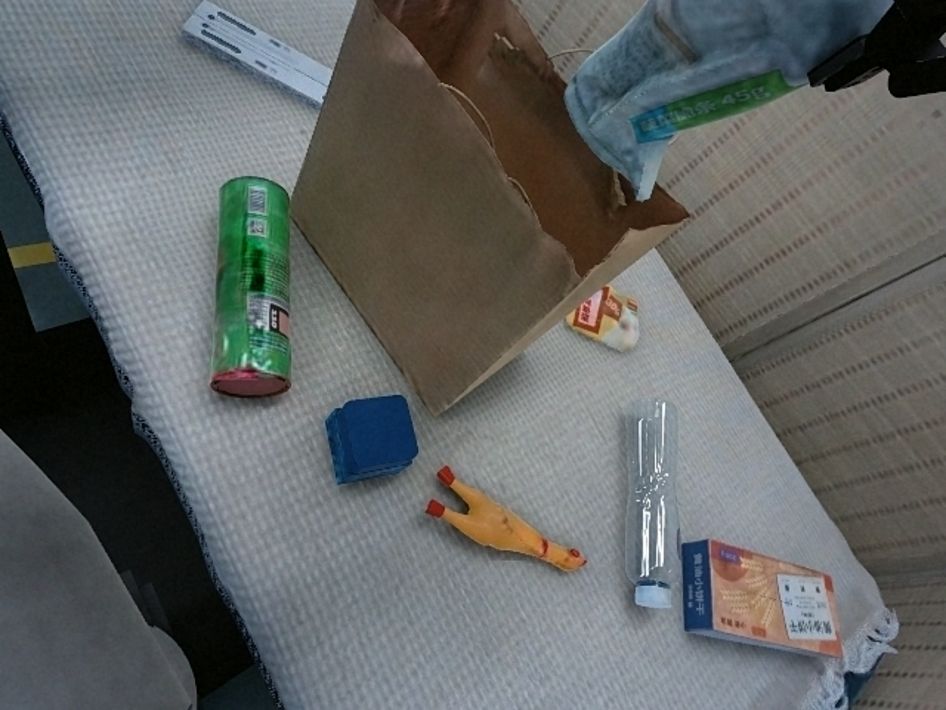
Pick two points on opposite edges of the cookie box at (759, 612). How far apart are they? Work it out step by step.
Physical size ≈ 10.3 cm
Opposite edges: (753, 644), (771, 556)
Size in the image = √((771 − 753)² + (644 − 556)²) = 90 px
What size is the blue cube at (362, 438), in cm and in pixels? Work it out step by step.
Physical size ≈ 8.2 cm
Opposite edges: (329, 445), (413, 428)
Size in the image = √((413 − 329)² + (445 − 428)²) = 86 px
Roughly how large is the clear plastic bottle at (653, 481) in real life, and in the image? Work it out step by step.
Physical size ≈ 20.9 cm
Opposite edges: (653, 398), (653, 585)
Size in the image = 585 − 398 = 187 px
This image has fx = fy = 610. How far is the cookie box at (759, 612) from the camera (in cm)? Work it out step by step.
Depth = focal length × physical size ÷ size in the image = 610 × 10.3 ÷ 90 = 69.8 cm
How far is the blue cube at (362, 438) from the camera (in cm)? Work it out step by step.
Depth = focal length × physical size ÷ size in the image = 610 × 8.2 ÷ 86 = 58.2 cm
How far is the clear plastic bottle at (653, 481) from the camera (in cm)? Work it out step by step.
Depth = focal length × physical size ÷ size in the image = 610 × 20.9 ÷ 187 = 68.2 cm
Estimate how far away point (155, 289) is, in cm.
56.8
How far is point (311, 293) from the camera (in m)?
0.637
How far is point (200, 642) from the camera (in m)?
0.954
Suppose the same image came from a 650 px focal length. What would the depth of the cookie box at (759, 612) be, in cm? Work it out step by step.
Depth = focal length × physical size ÷ size in the image = 650 × 10.3 ÷ 90 = 74.4 cm
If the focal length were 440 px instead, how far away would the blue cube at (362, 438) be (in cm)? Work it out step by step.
Depth = focal length × physical size ÷ size in the image = 440 × 8.2 ÷ 86 = 42.0 cm
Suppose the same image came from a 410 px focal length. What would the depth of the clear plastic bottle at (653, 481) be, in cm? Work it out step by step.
Depth = focal length × physical size ÷ size in the image = 410 × 20.9 ÷ 187 = 45.8 cm
